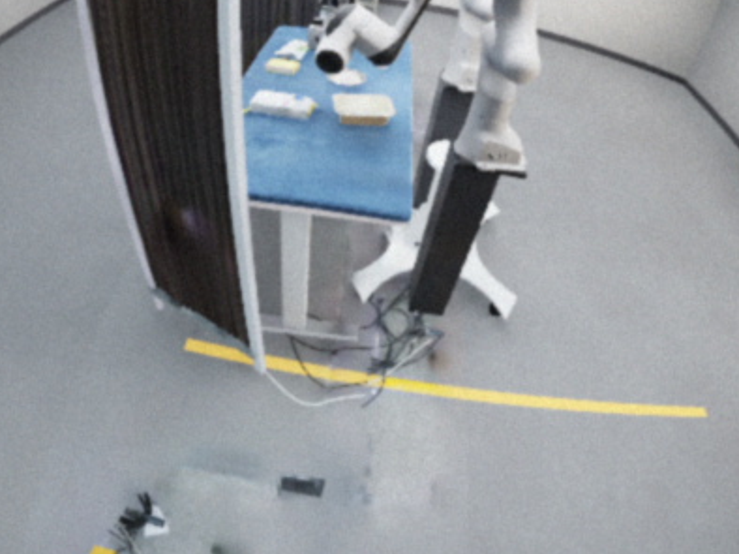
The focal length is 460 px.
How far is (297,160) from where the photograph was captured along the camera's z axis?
1176 mm

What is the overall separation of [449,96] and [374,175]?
669 mm

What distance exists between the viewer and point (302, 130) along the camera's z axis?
127.2 cm

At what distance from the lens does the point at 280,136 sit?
1241 mm

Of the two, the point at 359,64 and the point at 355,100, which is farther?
the point at 359,64

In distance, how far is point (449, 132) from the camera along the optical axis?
1739 millimetres

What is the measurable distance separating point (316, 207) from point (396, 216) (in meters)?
0.195

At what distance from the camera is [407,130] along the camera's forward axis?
1.342 meters

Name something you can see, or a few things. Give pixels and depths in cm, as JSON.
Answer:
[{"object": "rectangular box", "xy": [361, 104], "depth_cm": 135.7}]

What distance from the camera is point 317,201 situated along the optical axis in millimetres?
1086

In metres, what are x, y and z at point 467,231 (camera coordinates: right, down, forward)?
(0.318, -0.144, 1.464)

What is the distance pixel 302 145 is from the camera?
4.014 feet

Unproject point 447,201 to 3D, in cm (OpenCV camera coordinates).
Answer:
(23.7, -22.7, 137.4)

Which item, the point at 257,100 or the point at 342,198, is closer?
the point at 342,198

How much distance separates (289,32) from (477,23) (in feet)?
2.670

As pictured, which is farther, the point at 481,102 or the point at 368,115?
the point at 368,115

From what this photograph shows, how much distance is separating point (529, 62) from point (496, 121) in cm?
22.4

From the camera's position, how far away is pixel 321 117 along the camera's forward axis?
52.40 inches
